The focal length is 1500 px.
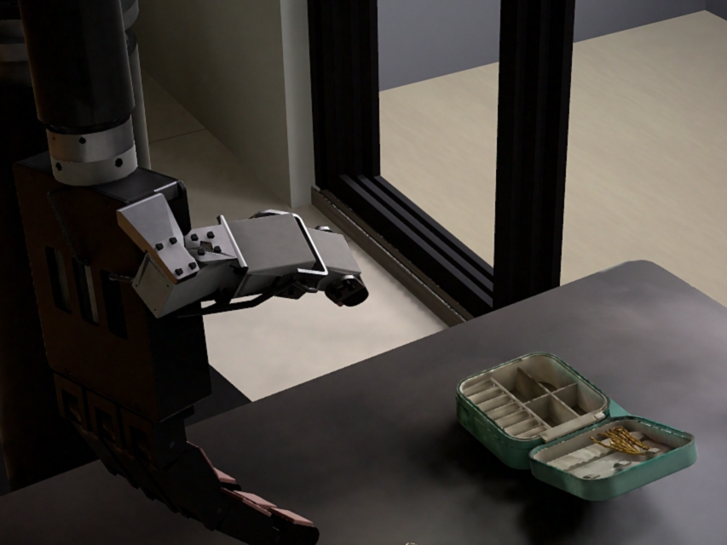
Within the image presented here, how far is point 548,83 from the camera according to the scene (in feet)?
7.43

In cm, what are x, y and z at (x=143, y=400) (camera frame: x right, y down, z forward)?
(-12.0, 7.0, 81.7)

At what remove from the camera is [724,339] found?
1.27 metres

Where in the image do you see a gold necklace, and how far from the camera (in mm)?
[634, 450], 1084 mm

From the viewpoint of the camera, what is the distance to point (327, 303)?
2.69 metres

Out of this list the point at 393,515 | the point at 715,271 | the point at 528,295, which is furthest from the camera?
the point at 715,271

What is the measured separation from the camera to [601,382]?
48.17 inches

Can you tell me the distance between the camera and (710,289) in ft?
8.87

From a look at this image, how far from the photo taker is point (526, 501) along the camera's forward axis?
3.604 feet

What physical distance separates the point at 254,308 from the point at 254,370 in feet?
0.63

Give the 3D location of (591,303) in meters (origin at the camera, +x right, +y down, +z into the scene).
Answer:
(0.202, 0.028, 1.326)

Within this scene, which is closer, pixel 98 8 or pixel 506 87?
pixel 98 8

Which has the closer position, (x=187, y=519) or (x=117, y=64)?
(x=117, y=64)

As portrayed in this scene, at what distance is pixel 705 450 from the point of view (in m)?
1.15

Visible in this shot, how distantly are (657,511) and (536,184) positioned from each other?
1283 millimetres

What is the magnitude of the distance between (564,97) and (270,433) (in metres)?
1.20

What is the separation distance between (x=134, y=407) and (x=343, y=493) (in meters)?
0.32

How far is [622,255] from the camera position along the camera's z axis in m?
2.81
